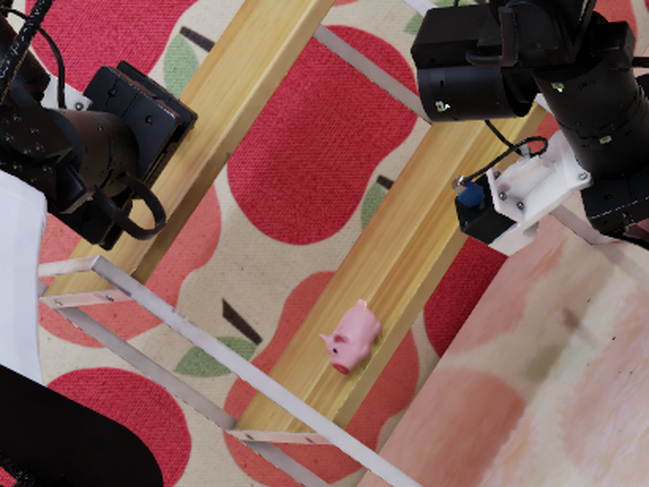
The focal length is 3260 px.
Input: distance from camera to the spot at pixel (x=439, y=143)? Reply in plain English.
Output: Relative to the camera, the spot at pixel (x=439, y=143) sits at a depth of 2.42 m.
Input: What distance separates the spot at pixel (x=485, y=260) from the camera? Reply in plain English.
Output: The spot at pixel (x=485, y=260) is at a depth of 2.68 m.
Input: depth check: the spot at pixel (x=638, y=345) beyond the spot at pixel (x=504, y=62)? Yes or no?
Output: Yes.
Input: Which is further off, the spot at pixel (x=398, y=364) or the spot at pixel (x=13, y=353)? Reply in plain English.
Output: Of the spot at pixel (x=398, y=364) and the spot at pixel (x=13, y=353), the one farther from the camera is the spot at pixel (x=398, y=364).
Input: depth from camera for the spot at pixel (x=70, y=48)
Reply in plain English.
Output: The distance between the lens and the spot at pixel (x=70, y=48) is 2.59 m.
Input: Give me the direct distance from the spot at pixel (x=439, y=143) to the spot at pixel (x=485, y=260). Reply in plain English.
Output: The real-world distance between the spot at pixel (x=439, y=143) and the spot at pixel (x=485, y=260) is approximately 0.28 m.
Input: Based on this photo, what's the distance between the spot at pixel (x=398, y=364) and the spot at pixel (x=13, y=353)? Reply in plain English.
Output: As the crow flies, the spot at pixel (x=398, y=364) to the spot at pixel (x=13, y=353) is 0.85 m.
